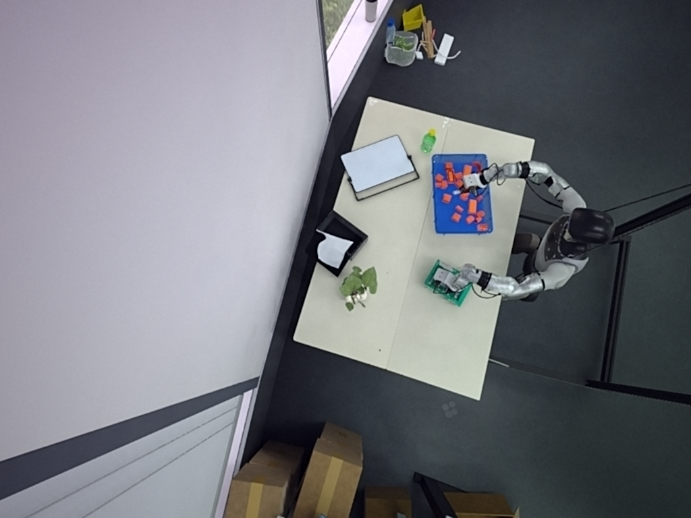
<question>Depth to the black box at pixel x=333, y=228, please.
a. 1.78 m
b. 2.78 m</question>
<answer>a</answer>
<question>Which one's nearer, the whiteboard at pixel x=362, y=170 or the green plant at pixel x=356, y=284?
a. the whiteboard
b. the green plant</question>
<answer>b</answer>
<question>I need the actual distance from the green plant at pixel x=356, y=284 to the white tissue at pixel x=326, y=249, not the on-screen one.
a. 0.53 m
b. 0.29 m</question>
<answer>b</answer>
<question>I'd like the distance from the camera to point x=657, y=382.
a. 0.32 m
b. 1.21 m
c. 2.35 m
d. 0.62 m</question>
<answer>c</answer>
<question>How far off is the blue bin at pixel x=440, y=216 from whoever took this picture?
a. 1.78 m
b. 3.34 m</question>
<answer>a</answer>
